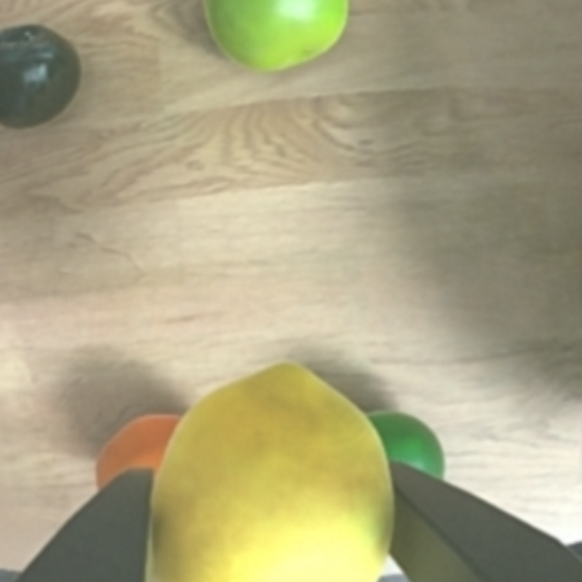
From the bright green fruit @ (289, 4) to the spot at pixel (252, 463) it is 8 inches.
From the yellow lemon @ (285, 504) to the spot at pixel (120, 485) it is 2 inches.
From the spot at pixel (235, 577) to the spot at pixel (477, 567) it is 2 inches.
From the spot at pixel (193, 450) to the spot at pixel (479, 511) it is 3 inches.
